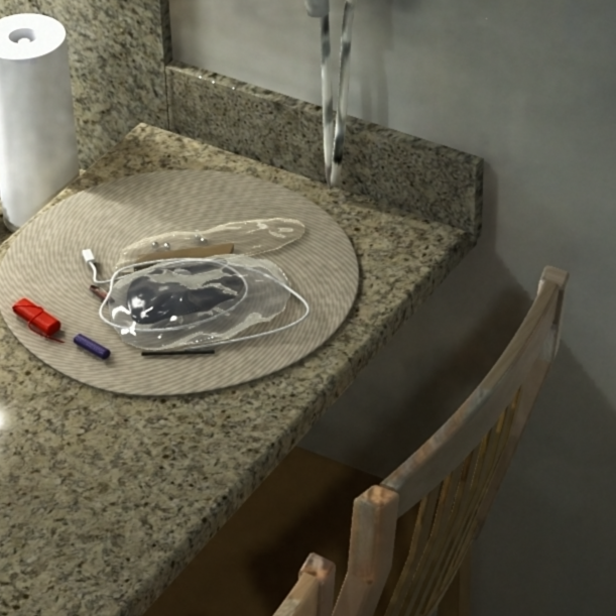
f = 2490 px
The distance from the camera to the chair at (312, 615) is two hundred fifty-three centimetres.
The spot at (404, 97) appears at a camera distance of three hundred nine centimetres.
The range from the camera to the clear plastic bag at (200, 309) is two hundred ninety-six centimetres.
